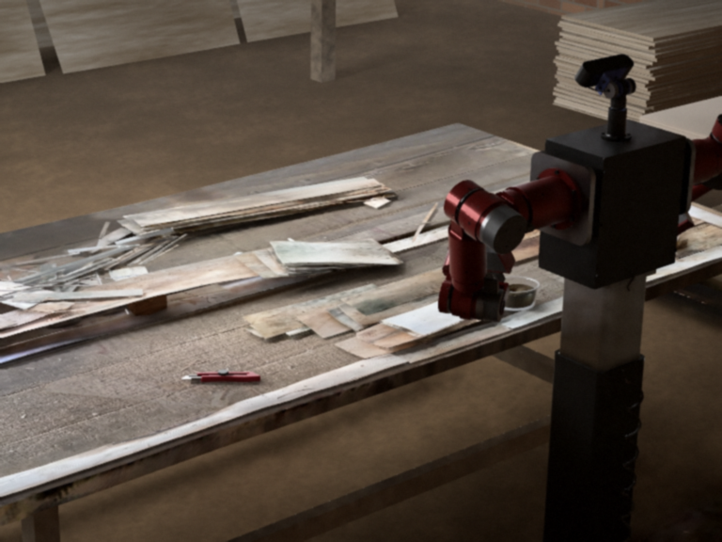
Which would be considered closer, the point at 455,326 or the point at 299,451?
the point at 455,326

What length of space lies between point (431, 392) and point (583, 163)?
2.012m

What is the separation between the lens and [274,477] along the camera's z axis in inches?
198.87

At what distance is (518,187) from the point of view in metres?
3.640

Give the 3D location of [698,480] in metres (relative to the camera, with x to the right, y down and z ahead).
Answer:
(1.035, 0.640, 5.027)

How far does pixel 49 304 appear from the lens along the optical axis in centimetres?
416.8

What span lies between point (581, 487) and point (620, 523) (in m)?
0.174

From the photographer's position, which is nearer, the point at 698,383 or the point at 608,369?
the point at 608,369

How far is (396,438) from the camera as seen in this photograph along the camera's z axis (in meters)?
5.289

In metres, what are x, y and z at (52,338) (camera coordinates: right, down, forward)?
(-0.765, 0.167, 4.068)

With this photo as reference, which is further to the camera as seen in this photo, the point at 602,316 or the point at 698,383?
the point at 698,383

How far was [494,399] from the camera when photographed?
218.30 inches

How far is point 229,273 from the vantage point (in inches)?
172.69

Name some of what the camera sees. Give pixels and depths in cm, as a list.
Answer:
- clear plastic cup (517,299): 427.6 cm
- white border strip (126,449): 352.8 cm

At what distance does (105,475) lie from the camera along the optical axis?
3454 millimetres

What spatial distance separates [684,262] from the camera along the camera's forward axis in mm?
4631

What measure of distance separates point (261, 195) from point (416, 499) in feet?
3.402

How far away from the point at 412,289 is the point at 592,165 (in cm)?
82.7
